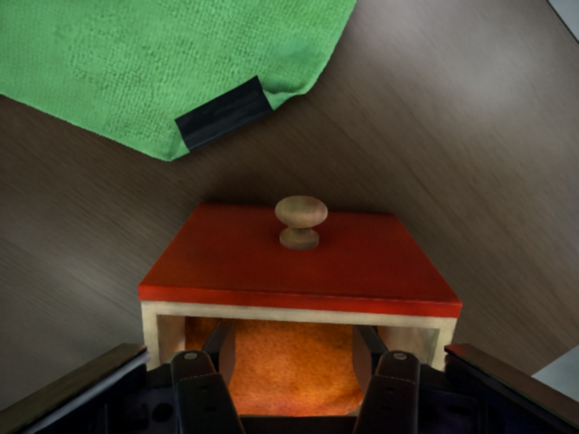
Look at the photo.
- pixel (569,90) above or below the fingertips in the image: Above.
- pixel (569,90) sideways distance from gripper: Right: 14 centimetres.
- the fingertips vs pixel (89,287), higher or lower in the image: Lower.
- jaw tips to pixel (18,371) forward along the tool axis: 9 centimetres.
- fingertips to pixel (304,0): 16 centimetres.
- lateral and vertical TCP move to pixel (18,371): Left: 20 centimetres / down: 6 centimetres.
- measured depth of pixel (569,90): 18 centimetres.
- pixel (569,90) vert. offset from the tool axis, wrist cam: Up: 12 centimetres.
